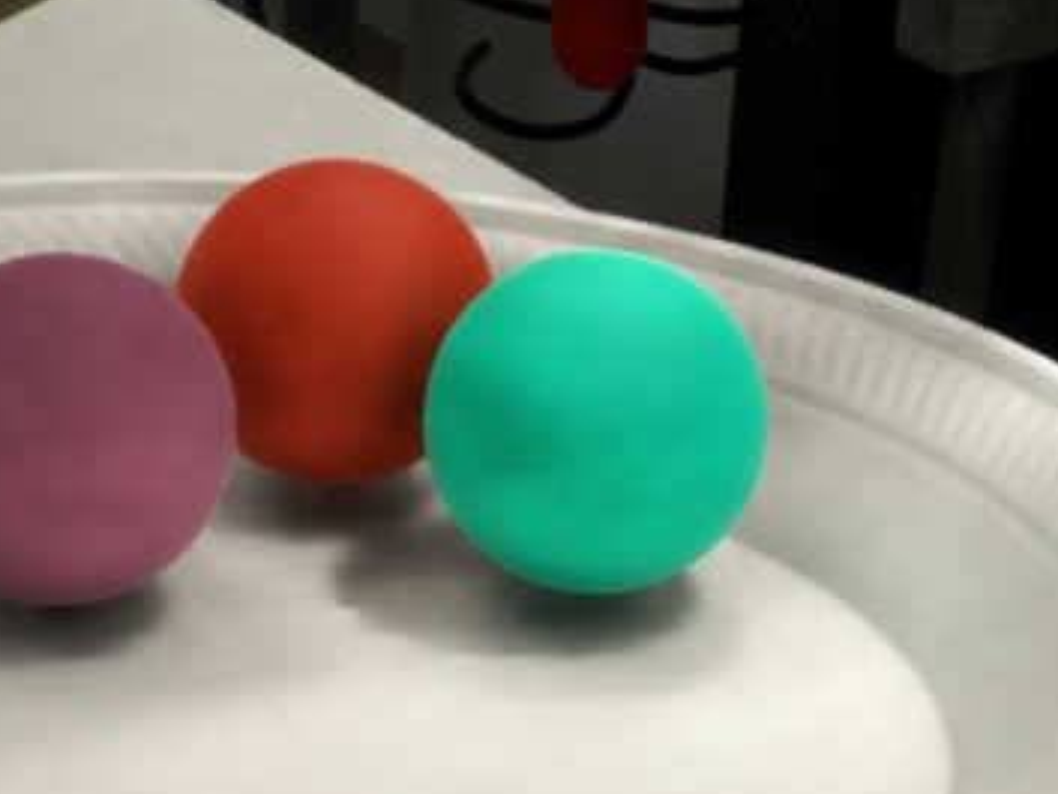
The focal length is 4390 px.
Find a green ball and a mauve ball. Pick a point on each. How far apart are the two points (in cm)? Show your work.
Green ball: at (588, 355), depth ≈ 49.3 cm
Mauve ball: at (61, 474), depth ≈ 47.9 cm
Gap across the image ≈ 5.9 cm
Depth gap = 49.3 − 47.9 = 1.4 cm
Distance = √(gap across the image² + depth gap²) = √(5.9² + 1.4²) = 6.1 cm
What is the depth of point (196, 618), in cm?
50.1
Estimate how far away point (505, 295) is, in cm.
50.3
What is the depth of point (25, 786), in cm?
45.8
